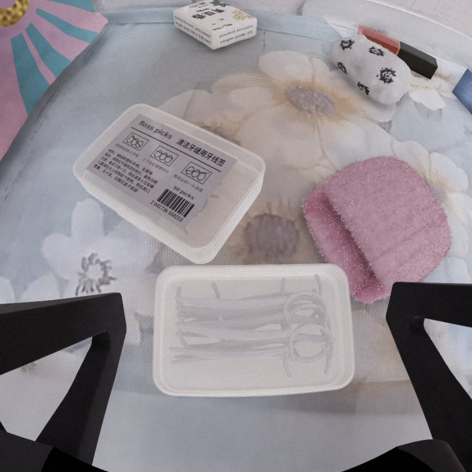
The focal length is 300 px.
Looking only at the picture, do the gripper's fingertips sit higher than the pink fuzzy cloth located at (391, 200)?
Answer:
No.
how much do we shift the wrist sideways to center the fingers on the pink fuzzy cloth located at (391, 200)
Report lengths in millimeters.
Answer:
It's 66 mm right.
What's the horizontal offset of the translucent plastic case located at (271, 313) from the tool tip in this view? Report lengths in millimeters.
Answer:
Should be 6 mm right.
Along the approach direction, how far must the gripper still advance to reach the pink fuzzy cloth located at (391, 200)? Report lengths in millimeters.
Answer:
Around 44 mm to go.
